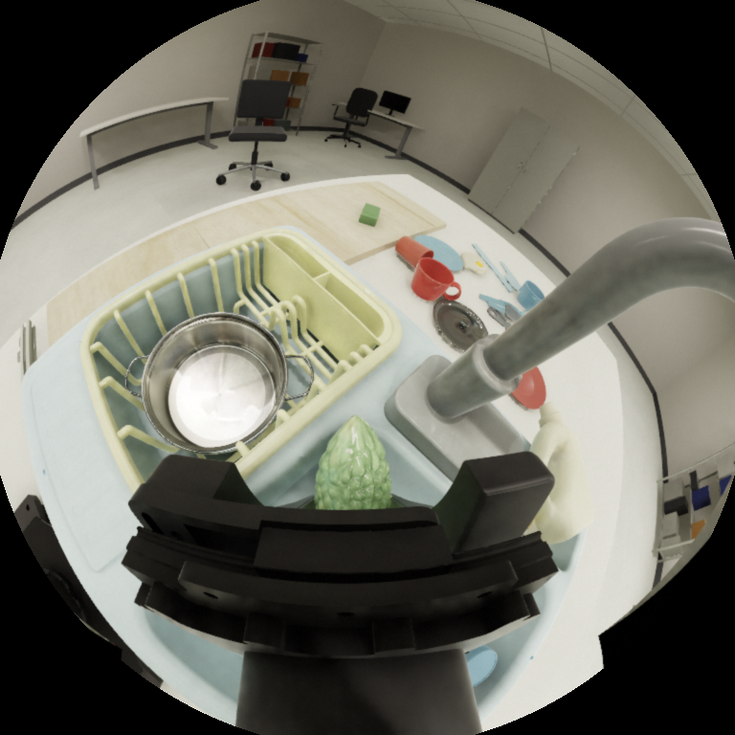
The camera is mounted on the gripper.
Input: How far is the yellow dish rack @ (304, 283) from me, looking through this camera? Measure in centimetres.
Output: Depth: 17.5 cm.
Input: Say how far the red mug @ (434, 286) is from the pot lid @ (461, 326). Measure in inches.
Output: That's roughly 2.7 in.
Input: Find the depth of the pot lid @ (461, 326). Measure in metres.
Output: The depth is 0.352 m.
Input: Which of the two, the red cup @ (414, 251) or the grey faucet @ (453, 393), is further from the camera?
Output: Farther: the red cup
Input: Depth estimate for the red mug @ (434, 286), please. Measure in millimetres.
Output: Looks like 333 mm.
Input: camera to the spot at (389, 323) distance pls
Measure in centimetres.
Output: 16.8 cm.
